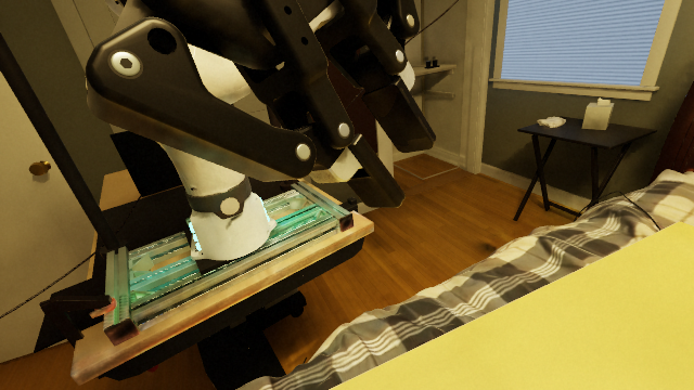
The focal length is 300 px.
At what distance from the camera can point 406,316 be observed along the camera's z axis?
2.284ft

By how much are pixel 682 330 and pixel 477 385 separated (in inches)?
5.69

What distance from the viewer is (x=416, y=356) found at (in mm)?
202

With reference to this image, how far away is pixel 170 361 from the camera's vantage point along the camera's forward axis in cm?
145.6

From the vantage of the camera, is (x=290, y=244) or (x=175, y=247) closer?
(x=290, y=244)

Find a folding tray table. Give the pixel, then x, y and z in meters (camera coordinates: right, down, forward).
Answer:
[608, 140], at (1.352, -0.283, 1.563)

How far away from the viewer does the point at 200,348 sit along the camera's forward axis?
1.360m

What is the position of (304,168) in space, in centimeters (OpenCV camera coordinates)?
(-1.3, -0.8, 9.5)

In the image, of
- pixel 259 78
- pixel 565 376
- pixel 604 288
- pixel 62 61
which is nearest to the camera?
pixel 259 78

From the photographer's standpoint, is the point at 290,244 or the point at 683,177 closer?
the point at 290,244

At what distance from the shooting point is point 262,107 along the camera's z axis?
185.3 centimetres

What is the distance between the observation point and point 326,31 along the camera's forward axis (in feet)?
0.396

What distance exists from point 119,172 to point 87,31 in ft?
2.275

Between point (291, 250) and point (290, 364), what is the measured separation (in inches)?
38.03

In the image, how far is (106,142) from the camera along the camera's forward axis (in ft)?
5.248

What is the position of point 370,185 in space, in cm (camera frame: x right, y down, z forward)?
(1.0, -0.4, 12.7)

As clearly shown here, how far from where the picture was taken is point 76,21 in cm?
137.4

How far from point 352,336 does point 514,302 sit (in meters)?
0.501
